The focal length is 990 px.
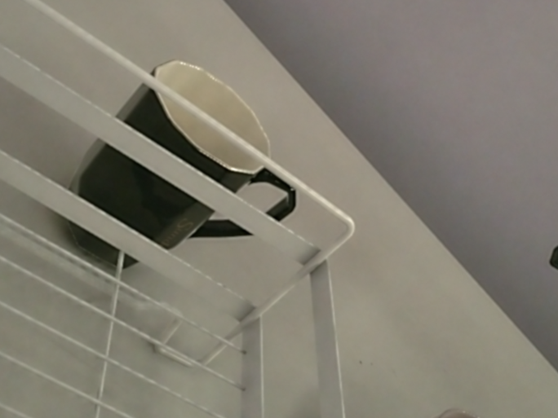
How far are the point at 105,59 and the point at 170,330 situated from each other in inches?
10.51

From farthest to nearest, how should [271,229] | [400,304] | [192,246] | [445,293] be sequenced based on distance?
[445,293] > [400,304] > [192,246] > [271,229]

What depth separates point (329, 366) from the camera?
0.50 metres

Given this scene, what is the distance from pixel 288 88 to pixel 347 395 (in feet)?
1.19

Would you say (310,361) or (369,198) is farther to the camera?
(369,198)

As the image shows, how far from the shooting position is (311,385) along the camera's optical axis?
66.9cm

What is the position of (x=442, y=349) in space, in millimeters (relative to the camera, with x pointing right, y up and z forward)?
(137, -118, 825)

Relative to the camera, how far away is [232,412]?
0.60m

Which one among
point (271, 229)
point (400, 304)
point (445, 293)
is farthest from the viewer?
point (445, 293)

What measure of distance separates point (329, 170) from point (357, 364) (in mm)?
228

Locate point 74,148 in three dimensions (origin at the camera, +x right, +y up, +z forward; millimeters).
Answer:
(-134, 40, 658)

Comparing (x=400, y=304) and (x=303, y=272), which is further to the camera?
(x=400, y=304)

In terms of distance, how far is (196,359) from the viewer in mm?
606

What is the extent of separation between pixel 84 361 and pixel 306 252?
0.435ft

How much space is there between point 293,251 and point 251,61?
41.7cm

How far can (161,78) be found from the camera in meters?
0.58

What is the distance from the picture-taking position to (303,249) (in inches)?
21.67

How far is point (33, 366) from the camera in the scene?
51.8cm

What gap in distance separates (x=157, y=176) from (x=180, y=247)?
12.9 cm

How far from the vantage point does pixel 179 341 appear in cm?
60.7

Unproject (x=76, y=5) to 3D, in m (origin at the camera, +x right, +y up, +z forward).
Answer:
(-0.159, 0.160, 0.778)

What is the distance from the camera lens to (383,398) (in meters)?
0.72

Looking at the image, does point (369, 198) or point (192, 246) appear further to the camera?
point (369, 198)
